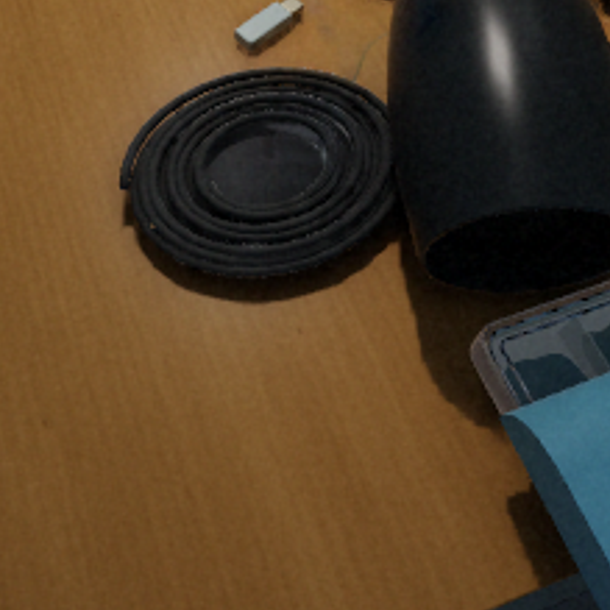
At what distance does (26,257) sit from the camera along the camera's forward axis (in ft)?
0.994

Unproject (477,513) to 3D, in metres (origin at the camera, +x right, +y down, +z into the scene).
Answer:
(0.055, 0.066, 0.281)

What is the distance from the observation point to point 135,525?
0.889 feet

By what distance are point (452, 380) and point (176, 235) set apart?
0.113 m

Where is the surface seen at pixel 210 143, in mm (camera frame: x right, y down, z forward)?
(-39, -66, 310)

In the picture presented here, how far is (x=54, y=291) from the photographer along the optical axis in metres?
0.299

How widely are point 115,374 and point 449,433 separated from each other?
120 mm

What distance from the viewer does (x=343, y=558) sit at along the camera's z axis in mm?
273

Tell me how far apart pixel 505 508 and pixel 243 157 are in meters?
0.157

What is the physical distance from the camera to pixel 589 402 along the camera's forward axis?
253 millimetres

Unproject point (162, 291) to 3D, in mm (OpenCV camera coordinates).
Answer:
(-56, -6, 302)

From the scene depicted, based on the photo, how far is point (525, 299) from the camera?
0.311 metres

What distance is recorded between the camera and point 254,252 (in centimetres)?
29.3

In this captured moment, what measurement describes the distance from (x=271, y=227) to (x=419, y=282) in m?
0.061

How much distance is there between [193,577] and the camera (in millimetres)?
267

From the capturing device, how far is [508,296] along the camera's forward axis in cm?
31.1
